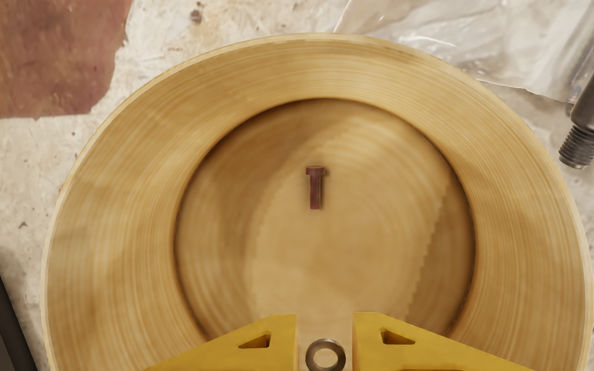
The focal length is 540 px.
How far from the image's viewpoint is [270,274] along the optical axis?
240 millimetres

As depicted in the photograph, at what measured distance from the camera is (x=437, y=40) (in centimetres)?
19.0

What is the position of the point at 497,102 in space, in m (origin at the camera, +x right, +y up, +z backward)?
(0.049, 0.021, -0.132)

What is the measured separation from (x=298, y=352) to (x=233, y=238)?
149 mm

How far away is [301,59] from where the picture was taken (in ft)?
0.51

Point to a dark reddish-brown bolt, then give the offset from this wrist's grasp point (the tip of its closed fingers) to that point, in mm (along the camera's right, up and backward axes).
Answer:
(314, 189), offset (3, 24, -136)

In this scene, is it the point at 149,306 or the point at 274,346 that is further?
the point at 149,306

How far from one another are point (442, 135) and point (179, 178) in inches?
4.20

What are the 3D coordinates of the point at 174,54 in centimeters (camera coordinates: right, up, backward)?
(-5.5, 5.9, -24.3)

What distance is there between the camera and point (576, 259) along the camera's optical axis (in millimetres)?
139

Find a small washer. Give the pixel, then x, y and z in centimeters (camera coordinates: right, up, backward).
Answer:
[309, 353], at (0.2, -3.0, -9.5)

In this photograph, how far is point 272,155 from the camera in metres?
0.24

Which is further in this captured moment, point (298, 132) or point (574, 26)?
point (298, 132)

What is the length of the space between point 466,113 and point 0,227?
21.7 centimetres

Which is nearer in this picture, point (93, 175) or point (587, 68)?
point (93, 175)

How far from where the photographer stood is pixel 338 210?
0.774 ft

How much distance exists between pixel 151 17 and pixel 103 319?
138 mm

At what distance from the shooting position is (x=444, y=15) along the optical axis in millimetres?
186

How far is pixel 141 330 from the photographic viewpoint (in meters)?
0.20
